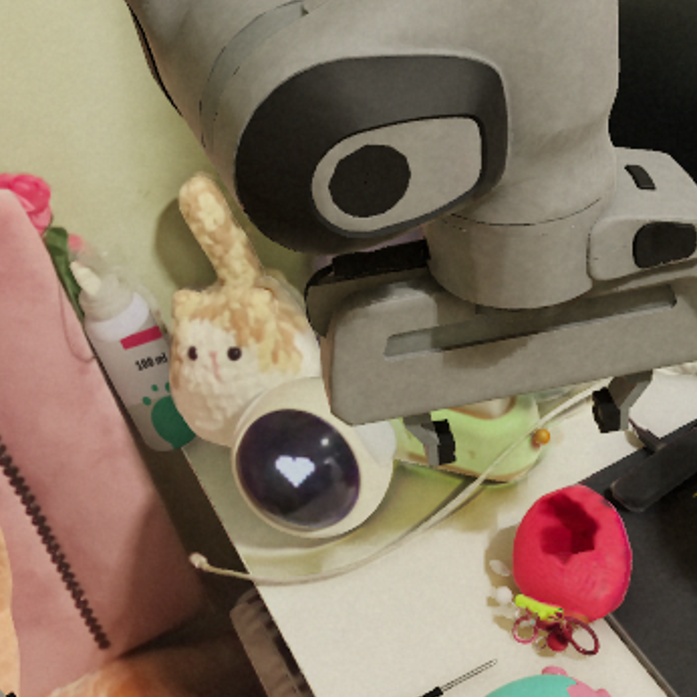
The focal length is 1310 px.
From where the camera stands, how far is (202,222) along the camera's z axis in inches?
33.60

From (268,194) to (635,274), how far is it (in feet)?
0.64

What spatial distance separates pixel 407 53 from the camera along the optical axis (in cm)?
49.2

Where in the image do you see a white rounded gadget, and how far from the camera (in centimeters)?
(299,476), 78.1 centimeters

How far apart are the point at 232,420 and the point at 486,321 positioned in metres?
0.28

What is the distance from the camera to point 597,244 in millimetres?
573

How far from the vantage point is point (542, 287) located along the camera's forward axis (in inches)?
22.75

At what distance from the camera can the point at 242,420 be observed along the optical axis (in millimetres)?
816

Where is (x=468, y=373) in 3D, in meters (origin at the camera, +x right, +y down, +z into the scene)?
(0.058, 0.012, 0.637)

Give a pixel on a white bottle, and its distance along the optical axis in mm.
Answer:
(109, 325), 866 mm

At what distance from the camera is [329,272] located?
0.61 metres

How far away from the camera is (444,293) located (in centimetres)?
60.6

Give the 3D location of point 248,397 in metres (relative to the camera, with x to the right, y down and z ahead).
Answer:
(-0.064, 0.031, 0.846)

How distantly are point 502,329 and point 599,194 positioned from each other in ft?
0.30

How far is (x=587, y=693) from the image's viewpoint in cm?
68.0

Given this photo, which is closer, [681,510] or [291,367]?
[681,510]

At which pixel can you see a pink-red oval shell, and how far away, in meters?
(550,540), 0.743 meters

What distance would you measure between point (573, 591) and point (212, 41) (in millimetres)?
369
